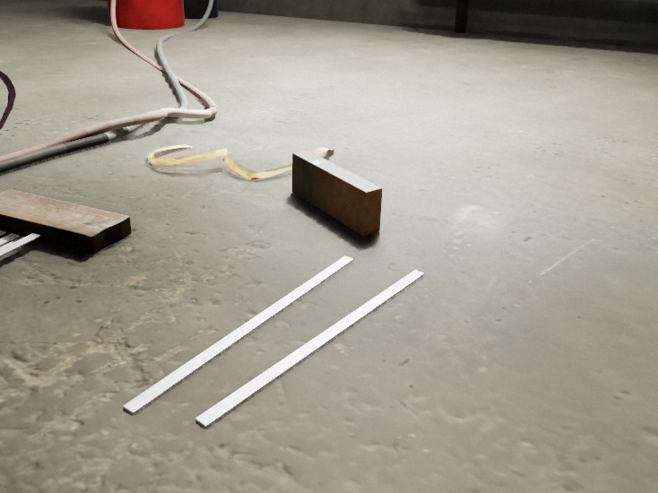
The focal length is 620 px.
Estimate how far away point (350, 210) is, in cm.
88.5
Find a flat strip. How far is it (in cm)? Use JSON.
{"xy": [13, 245], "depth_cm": 77.1}
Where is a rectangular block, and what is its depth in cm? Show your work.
Position in the image: (314, 182)
Opposite edges: (325, 212), (347, 170)
Apparent size = √((347 − 325)² + (212 − 170)²) = 47 px
Actual size ≈ 7.3 cm
Distance from the camera = focal length × actual size / apparent size = 620 × 7.3 / 47 = 96.3 cm
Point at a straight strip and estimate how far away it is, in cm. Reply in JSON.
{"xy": [335, 267], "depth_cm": 78.1}
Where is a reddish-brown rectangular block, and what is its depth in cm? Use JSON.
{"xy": [19, 211], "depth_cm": 83.3}
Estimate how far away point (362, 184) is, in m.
0.874
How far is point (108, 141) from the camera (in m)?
1.193
